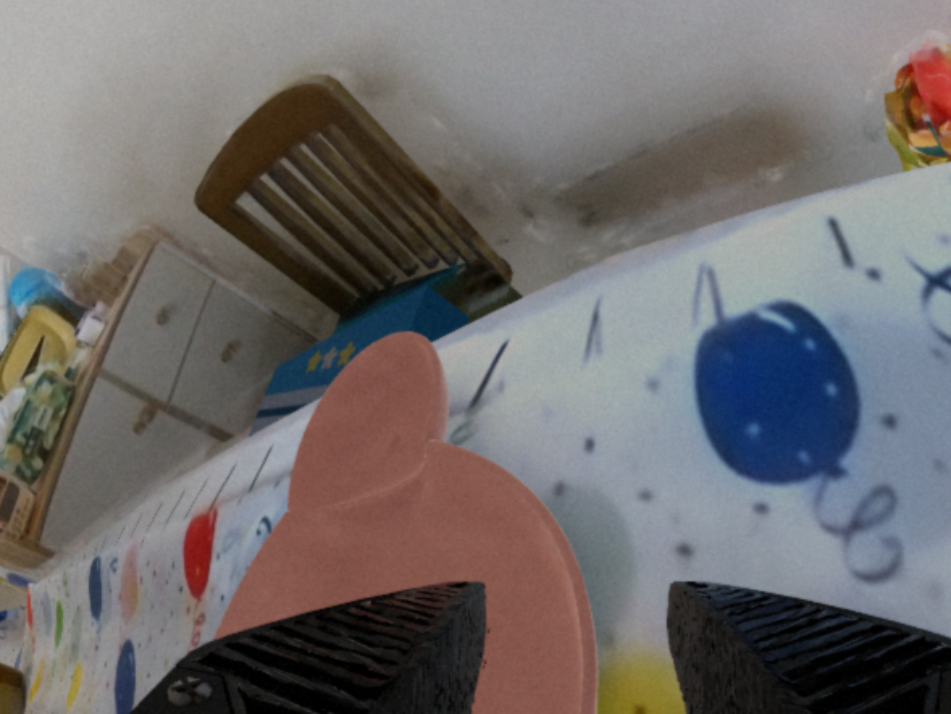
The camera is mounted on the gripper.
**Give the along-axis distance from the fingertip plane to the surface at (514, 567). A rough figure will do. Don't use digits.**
Five centimetres

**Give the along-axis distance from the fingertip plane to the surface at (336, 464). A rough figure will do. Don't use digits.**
Eleven centimetres

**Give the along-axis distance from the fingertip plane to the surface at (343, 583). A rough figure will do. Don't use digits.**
Nine centimetres

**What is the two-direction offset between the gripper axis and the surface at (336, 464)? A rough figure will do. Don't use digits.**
Left: eight centimetres, up: zero centimetres

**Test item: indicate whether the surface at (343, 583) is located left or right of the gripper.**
Left

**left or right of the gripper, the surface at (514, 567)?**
Left

